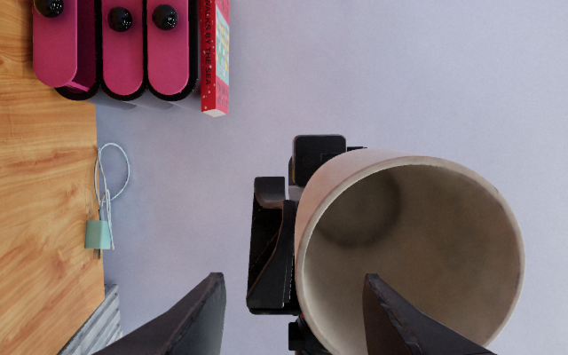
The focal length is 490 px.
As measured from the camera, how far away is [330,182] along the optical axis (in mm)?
170

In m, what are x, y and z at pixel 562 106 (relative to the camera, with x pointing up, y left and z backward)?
(0.122, -0.481, -0.845)

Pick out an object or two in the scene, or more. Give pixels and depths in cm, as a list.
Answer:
- red book (213, 19): 63.9 cm
- usb charger (96, 235): 73.0 cm

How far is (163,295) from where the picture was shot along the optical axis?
2.934ft

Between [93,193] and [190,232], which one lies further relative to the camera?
[190,232]

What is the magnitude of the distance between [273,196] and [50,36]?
15.38 inches

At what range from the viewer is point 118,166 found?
850mm

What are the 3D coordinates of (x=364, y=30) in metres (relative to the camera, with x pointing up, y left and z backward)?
(0.245, -0.134, -0.815)

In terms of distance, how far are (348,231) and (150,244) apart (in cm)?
67.4

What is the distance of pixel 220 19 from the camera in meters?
0.68

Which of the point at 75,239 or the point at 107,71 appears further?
the point at 75,239

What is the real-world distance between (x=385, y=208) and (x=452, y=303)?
7.9 centimetres

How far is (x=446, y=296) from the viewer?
20.1 cm

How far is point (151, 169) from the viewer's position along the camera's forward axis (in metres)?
0.85

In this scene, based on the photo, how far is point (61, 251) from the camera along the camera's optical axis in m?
0.66

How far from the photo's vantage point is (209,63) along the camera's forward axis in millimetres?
643

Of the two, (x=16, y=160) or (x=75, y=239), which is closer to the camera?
(x=16, y=160)

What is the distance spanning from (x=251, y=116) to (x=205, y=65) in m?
0.20
